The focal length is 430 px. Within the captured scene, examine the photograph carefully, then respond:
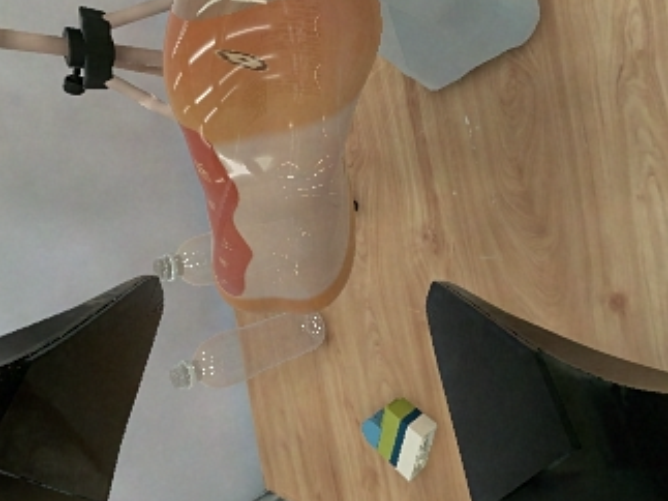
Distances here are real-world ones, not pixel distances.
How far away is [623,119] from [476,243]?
157 mm

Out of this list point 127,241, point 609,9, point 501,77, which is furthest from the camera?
point 127,241

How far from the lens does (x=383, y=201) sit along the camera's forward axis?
0.50 meters

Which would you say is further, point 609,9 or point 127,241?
point 127,241

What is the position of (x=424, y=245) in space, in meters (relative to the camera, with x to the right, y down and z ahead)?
(0.097, -0.009, 0.470)

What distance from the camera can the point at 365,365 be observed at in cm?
56.9

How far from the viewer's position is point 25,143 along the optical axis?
0.60 meters

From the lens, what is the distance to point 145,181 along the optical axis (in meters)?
0.72

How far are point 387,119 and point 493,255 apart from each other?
18.3 cm

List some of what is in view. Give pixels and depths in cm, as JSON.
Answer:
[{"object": "clear bottle", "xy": [292, 334], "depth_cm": 56.4}]

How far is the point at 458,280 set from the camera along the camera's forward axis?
0.45 m

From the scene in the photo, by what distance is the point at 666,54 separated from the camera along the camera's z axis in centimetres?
30.0

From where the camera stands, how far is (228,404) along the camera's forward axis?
80.1 centimetres

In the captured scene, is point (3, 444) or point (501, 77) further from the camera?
point (501, 77)

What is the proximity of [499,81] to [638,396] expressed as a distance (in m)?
0.37

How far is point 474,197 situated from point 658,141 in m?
0.15

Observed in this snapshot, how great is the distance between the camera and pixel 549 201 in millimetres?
374

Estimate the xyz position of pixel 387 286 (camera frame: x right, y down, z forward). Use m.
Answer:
(0.063, 0.038, 0.517)
